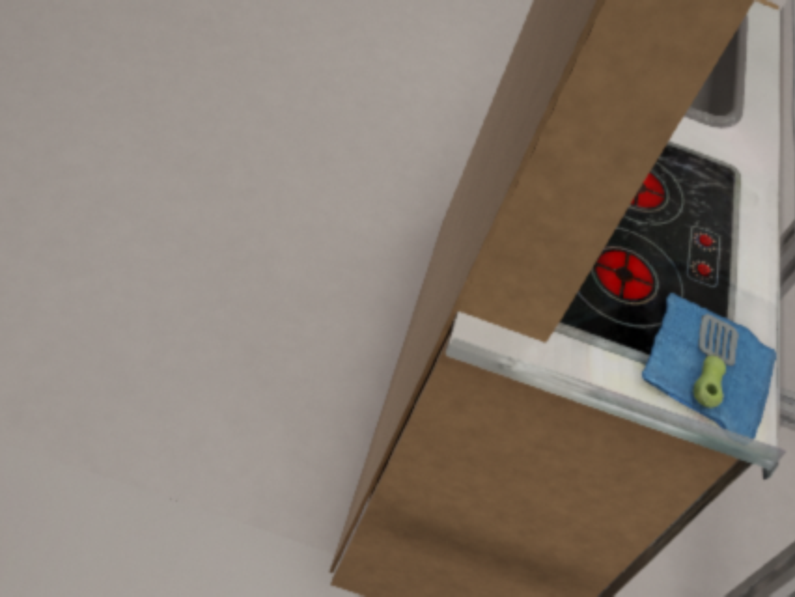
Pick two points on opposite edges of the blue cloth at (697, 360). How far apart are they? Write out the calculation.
True size ≈ 10.6 cm
Edge pixels: (653, 339), (768, 393)
Apparent size = sqrt((768 - 653)^2 + (393 - 339)^2) = 127 px
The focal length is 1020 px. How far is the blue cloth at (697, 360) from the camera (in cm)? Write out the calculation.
Distance = focal length * true size / apparent size = 1020 * 10.6 / 127 = 85.1 cm
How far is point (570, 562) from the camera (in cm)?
102.5
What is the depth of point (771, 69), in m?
1.126
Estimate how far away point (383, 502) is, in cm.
101.5
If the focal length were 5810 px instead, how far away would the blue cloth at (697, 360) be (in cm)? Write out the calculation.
Distance = focal length * true size / apparent size = 5810 * 10.6 / 127 = 484.9 cm
